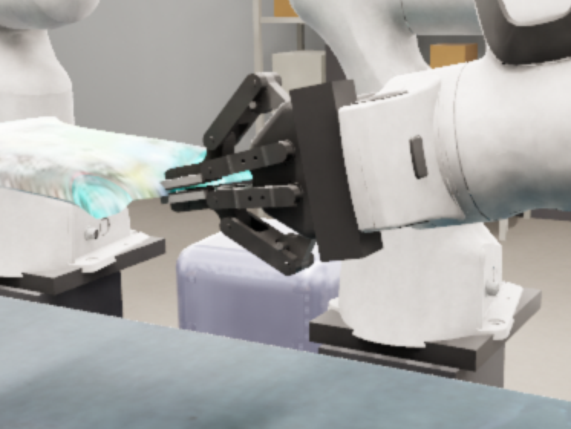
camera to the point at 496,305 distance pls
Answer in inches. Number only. 38.0
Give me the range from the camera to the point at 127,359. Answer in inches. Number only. 35.7
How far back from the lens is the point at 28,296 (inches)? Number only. 44.1
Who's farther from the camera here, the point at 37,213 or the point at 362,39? point at 37,213
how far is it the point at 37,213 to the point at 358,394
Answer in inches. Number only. 19.4
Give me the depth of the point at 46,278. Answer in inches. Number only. 43.8
